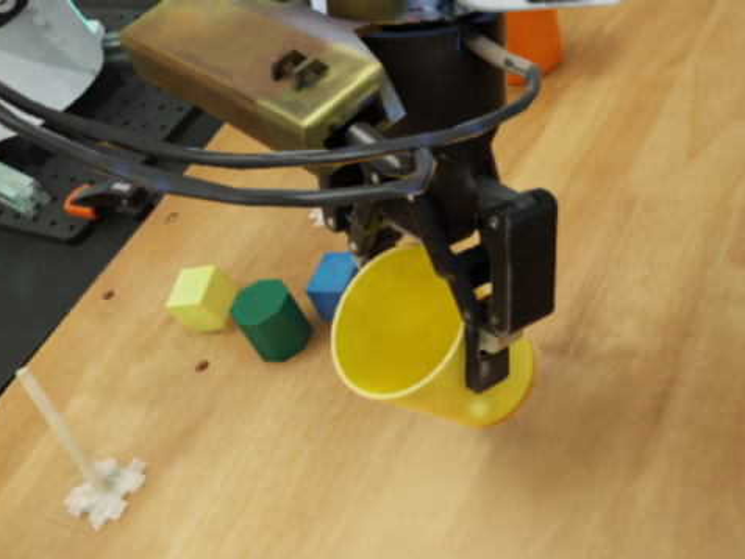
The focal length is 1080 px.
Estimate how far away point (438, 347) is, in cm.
56.8
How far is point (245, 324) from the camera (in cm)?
65.2
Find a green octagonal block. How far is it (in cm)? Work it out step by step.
Position in the image: (288, 330)
Edges: (248, 286), (294, 355)
Size in pixels = √((294 − 248)² + (355 − 286)²) = 83 px
Physical size ≈ 5.2 cm
Distance from the camera = focal length × physical size ÷ size in pixels = 1080 × 5.2 ÷ 83 = 67.7 cm
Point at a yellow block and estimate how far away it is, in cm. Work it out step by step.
Position in the image: (200, 294)
Edges: (192, 330), (219, 268)
Size in pixels = √((219 − 192)² + (330 − 268)²) = 68 px
Physical size ≈ 4.5 cm
Distance from the camera = focal length × physical size ÷ size in pixels = 1080 × 4.5 ÷ 68 = 71.5 cm
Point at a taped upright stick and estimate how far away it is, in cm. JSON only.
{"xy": [99, 484], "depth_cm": 64.2}
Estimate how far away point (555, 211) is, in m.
0.429
